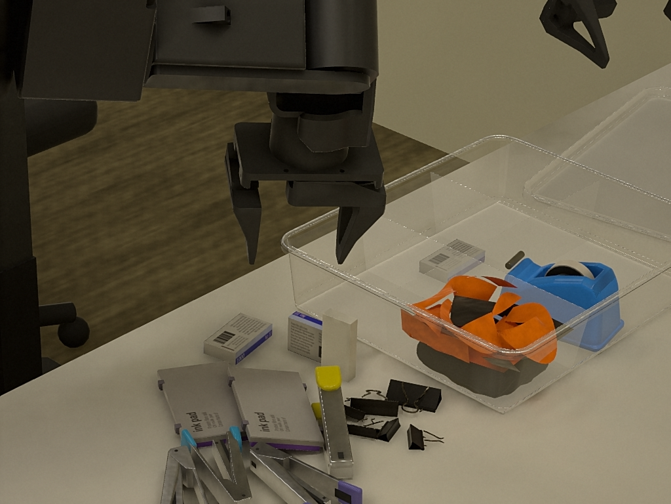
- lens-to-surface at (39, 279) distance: 306 cm.
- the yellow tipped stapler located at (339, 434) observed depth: 136 cm.
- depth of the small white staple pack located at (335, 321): 144 cm.
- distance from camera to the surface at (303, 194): 135 cm.
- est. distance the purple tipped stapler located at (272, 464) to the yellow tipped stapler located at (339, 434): 6 cm.
